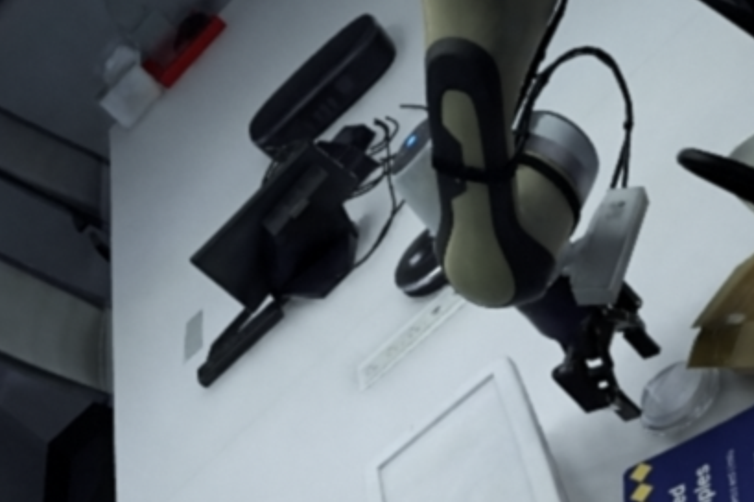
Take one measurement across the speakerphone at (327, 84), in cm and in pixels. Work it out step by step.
True size ≈ 32.2 cm
Edges: (259, 149), (385, 31)
Apparent size = √((385 - 259)² + (149 - 31)²) = 173 px
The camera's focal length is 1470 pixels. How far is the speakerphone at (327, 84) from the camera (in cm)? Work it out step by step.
Distance = focal length · true size / apparent size = 1470 · 32.2 / 173 = 273.6 cm
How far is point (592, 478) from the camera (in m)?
1.468
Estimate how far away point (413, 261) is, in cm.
201.4
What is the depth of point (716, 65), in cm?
184.8
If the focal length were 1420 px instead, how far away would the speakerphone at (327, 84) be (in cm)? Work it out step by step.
Distance = focal length · true size / apparent size = 1420 · 32.2 / 173 = 264.3 cm
